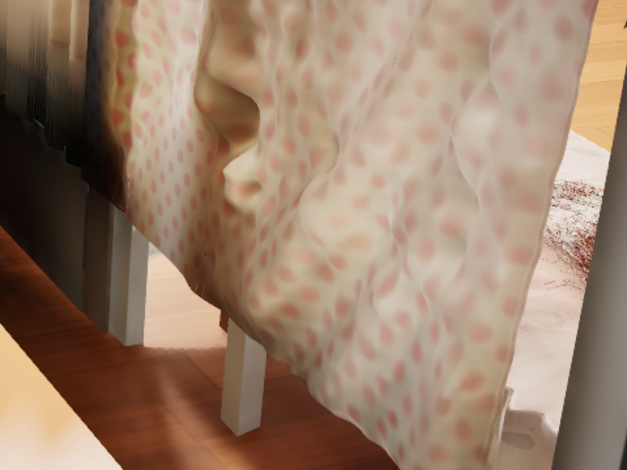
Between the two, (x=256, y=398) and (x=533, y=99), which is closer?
(x=533, y=99)

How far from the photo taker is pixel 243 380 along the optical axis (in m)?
2.55

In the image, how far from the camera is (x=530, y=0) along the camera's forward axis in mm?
1726

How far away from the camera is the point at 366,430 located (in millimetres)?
2115

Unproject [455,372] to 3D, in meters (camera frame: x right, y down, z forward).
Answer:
(0.150, 0.146, 1.895)

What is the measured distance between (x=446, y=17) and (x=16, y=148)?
139.0 cm

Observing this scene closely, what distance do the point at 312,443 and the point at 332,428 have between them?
54 mm

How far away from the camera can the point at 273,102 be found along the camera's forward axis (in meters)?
2.26

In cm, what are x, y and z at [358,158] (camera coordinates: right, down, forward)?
(5.0, -8.5, 200.3)

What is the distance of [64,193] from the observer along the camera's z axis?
2896mm

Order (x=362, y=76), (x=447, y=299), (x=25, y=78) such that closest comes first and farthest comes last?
1. (x=447, y=299)
2. (x=362, y=76)
3. (x=25, y=78)

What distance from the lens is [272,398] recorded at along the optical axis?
2.70m

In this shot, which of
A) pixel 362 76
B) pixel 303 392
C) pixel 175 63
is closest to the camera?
pixel 362 76

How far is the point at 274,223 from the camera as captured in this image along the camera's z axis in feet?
7.28

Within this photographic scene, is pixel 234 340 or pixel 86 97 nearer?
pixel 234 340

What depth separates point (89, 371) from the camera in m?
2.72

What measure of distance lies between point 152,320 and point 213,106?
656 mm

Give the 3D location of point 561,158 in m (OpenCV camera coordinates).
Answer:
(0.242, -0.075, 1.749)

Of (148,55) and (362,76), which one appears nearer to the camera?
(362,76)

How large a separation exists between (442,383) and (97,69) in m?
0.98

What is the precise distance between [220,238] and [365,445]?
1.381 feet

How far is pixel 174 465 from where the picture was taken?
2498 millimetres

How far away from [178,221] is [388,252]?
528 millimetres
